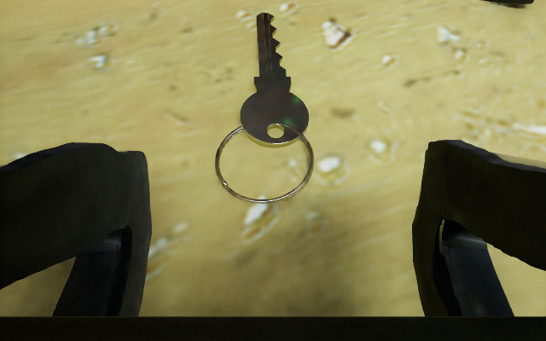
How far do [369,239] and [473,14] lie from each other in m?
0.071

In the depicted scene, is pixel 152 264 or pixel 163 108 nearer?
pixel 152 264

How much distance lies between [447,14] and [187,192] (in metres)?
0.082

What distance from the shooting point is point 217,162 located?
5.31 inches

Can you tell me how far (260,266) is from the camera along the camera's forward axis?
0.124m

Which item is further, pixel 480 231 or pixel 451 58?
pixel 451 58

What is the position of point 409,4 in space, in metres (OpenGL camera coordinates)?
(0.036, 0.043, -0.162)

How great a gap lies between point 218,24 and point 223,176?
0.046 meters

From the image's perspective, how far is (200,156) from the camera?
0.450 feet

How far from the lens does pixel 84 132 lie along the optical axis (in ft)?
0.461

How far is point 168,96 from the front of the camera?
146mm

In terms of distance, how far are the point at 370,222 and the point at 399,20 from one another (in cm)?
5.9

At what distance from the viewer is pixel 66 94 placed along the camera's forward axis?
0.480ft

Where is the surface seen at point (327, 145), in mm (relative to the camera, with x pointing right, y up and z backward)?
(12, 6, -139)

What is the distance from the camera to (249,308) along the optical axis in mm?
119

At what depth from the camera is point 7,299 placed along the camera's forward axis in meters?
0.120

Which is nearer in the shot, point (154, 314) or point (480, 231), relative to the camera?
point (480, 231)
